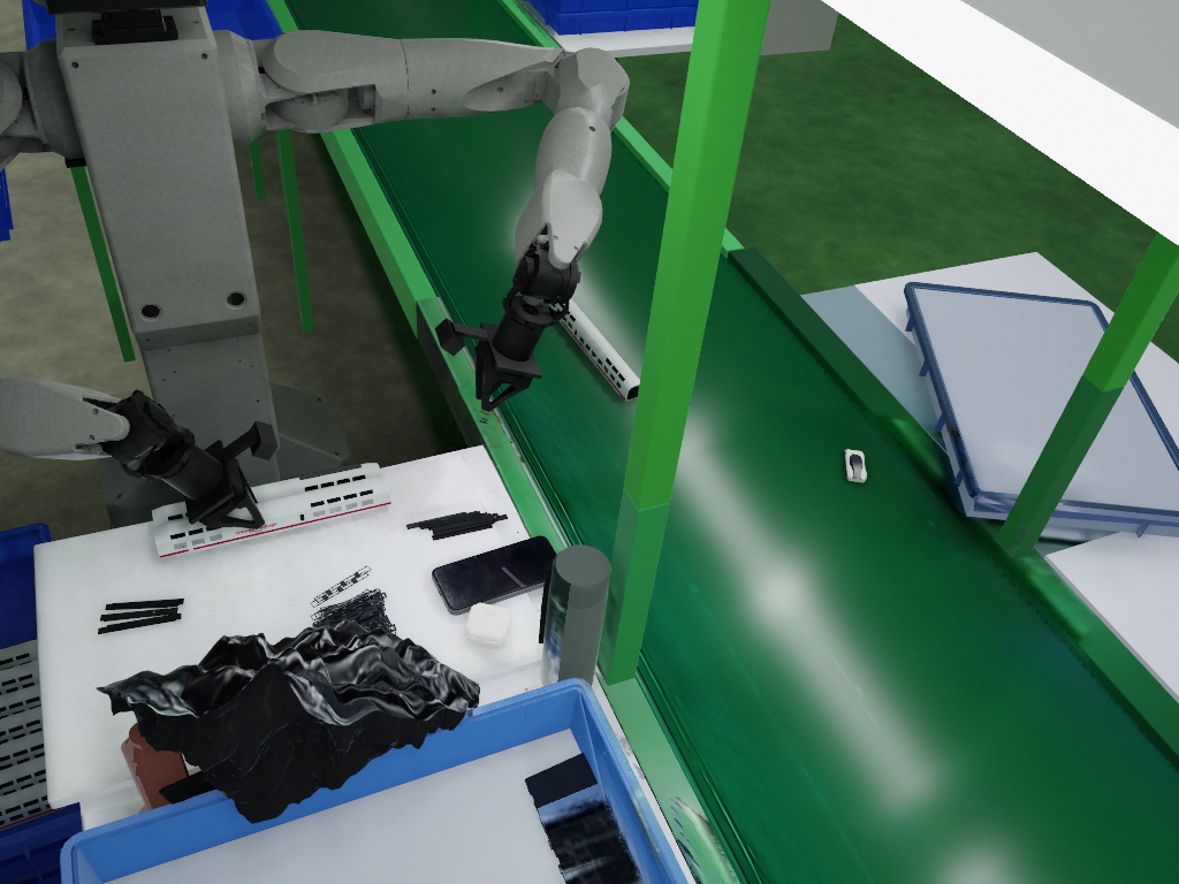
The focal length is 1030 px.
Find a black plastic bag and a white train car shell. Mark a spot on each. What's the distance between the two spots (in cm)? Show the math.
Black plastic bag: at (267, 759), depth ≈ 103.1 cm
White train car shell: at (275, 516), depth ≈ 135.6 cm
Gap in the image plane ≈ 23.8 cm
Depth gap = 135.6 - 103.1 = 32.5 cm
Straight-line distance = sqrt(gap in the image plane^2 + depth gap^2) = sqrt(23.8^2 + 32.5^2) = 40.3 cm
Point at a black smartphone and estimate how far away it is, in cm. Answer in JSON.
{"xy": [478, 577], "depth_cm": 135.2}
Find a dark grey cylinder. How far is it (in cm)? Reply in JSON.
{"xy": [579, 642], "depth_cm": 117.6}
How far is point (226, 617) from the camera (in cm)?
128.5
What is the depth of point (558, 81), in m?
1.56
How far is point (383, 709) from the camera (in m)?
1.09
